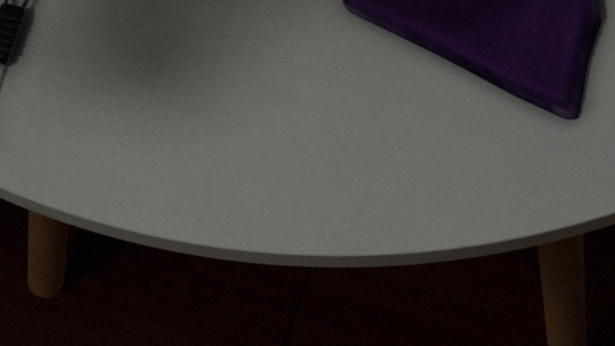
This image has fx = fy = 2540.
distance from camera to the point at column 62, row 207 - 1.2 metres
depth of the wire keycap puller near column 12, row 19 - 1.2 metres
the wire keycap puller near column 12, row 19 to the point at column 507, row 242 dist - 0.3 metres
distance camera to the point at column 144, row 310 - 2.0 metres
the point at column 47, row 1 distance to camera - 1.2 metres
